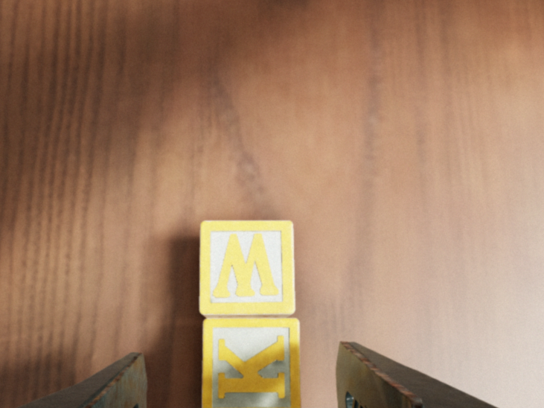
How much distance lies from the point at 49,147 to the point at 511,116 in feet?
0.58

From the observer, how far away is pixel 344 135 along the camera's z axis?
23.4 centimetres

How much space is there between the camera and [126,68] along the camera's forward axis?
0.773 ft

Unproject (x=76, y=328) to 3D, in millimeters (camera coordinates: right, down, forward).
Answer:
(-69, 44, 213)

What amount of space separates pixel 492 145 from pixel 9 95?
0.611 feet

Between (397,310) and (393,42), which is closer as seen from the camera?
(397,310)

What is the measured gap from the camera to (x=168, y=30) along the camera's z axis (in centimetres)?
24.0

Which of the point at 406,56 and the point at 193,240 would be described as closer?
the point at 193,240

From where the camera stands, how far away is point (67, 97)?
232 millimetres

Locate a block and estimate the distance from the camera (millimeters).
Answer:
[247,368], 183 millimeters

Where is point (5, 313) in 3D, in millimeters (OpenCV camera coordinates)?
(-94, 39, 212)

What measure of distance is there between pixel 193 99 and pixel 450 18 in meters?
0.11

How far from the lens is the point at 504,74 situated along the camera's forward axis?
0.24m

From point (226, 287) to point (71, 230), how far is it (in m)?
0.07

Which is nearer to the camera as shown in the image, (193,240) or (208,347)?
(208,347)

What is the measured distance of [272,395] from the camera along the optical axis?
183mm

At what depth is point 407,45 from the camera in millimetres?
244

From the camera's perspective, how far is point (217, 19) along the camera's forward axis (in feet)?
0.80
